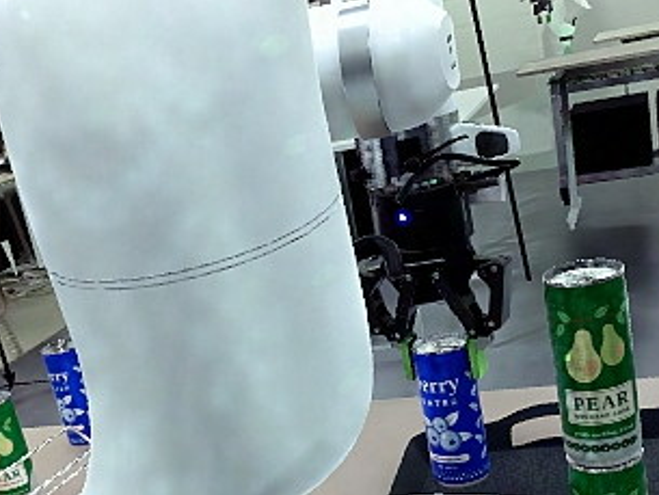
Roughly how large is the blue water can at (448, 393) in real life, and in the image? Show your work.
Real size ~ 13.9 cm
Edge pixels: (438, 333), (465, 486)
Apparent size = sqrt((465 - 438)**2 + (486 - 333)**2) = 155 px
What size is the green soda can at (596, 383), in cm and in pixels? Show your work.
Real size ~ 14.0 cm
Edge pixels: (581, 259), (607, 466)
Apparent size = sqrt((607 - 581)**2 + (466 - 259)**2) = 209 px
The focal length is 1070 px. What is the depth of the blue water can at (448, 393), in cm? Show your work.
Distance = focal length * real size / apparent size = 1070 * 13.9 / 155 = 96.0 cm
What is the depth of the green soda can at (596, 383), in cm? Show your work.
Distance = focal length * real size / apparent size = 1070 * 14.0 / 209 = 71.7 cm
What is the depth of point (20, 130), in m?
0.338
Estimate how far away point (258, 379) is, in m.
0.362
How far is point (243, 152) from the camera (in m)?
0.332
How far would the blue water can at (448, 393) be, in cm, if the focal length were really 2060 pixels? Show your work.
Distance = focal length * real size / apparent size = 2060 * 13.9 / 155 = 184.7 cm
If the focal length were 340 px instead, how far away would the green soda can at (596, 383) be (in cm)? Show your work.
Distance = focal length * real size / apparent size = 340 * 14.0 / 209 = 22.8 cm
